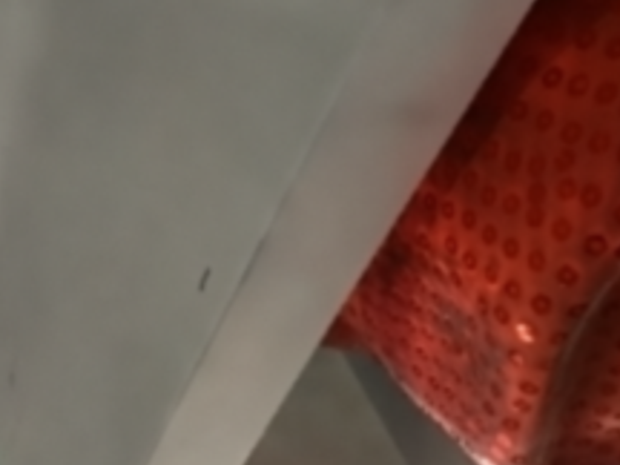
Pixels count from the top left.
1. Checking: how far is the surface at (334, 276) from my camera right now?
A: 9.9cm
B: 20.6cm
B
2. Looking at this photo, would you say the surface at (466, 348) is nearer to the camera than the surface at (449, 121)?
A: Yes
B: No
B
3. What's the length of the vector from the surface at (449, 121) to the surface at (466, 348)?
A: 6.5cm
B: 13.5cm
A
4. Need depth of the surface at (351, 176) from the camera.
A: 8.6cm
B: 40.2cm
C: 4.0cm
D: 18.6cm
D
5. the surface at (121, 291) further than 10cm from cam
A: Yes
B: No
A
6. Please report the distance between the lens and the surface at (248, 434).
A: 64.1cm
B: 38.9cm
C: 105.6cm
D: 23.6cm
D
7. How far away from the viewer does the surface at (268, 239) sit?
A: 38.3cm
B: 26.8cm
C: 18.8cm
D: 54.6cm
C
